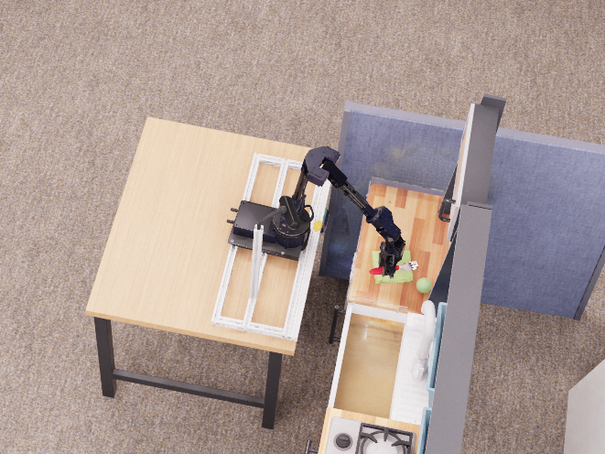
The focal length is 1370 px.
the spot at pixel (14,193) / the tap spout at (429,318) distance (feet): 5
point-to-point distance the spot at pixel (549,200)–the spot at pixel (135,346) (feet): 4
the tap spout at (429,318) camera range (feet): 11
